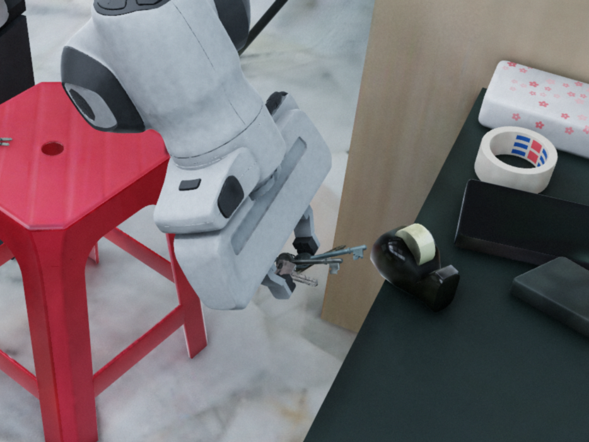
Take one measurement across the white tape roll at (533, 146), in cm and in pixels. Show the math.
True span: about 9.1 cm
Edges: (479, 149), (554, 166)
Span in pixels = sqrt((554 - 479)^2 + (166 - 149)^2) = 77 px
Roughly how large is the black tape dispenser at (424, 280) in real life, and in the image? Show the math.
True span: about 10.2 cm
Edges: (389, 230), (444, 308)
Span in pixels = sqrt((444 - 389)^2 + (308 - 230)^2) = 95 px
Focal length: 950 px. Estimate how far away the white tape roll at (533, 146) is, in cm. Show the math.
Distance from the camera = focal length * true span / span in pixels = 950 * 9.1 / 77 = 112.3 cm
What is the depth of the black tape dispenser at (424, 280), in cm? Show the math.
Distance from the camera = focal length * true span / span in pixels = 950 * 10.2 / 95 = 102.0 cm
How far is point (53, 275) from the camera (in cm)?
129.9
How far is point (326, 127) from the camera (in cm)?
217.4
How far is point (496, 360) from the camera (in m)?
0.97
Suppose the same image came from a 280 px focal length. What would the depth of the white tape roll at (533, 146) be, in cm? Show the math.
Distance from the camera = focal length * true span / span in pixels = 280 * 9.1 / 77 = 33.1 cm
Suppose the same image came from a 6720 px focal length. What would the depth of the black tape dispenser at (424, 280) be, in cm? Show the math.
Distance from the camera = focal length * true span / span in pixels = 6720 * 10.2 / 95 = 721.5 cm
